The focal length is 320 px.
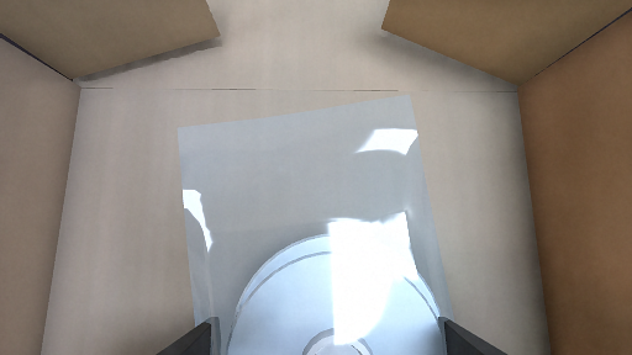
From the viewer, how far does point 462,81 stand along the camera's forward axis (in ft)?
0.474

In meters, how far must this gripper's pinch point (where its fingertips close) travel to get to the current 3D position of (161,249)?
0.074

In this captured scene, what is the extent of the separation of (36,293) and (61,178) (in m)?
0.045

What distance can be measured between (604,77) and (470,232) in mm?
69

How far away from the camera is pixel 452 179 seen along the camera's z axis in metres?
0.136

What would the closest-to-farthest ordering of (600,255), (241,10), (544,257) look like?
1. (600,255)
2. (544,257)
3. (241,10)

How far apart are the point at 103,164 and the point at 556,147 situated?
184 mm

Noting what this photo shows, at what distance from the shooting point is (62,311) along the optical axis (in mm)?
123

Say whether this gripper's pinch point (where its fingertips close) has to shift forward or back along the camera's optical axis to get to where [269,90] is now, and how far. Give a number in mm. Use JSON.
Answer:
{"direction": "forward", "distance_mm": 31}

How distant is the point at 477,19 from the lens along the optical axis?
0.388ft

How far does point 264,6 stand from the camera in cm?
15.1

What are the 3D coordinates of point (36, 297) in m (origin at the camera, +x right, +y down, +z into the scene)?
(-0.105, 0.045, 0.119)

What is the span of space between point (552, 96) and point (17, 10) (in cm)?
19.1

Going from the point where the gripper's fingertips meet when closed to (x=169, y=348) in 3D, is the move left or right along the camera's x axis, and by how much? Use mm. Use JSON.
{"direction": "left", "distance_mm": 43}

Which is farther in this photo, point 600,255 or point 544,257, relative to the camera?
point 544,257

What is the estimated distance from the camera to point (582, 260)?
110mm

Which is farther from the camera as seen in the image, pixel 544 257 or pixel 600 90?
pixel 544 257

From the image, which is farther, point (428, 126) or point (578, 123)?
point (428, 126)

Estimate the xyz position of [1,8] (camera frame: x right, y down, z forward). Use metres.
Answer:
(-0.098, -0.053, 0.098)

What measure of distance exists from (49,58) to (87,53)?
1.3 centimetres

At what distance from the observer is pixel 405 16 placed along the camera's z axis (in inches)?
5.15

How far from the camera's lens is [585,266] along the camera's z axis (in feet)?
0.356

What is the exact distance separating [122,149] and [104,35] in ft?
0.149

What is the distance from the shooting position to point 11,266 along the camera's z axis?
0.109 m

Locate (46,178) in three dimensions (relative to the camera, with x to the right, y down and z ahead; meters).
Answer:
(-0.105, 0.000, 0.123)

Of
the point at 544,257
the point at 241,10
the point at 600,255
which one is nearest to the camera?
the point at 600,255

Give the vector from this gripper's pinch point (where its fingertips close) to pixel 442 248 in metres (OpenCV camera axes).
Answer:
(0.048, -0.025, 0.020)
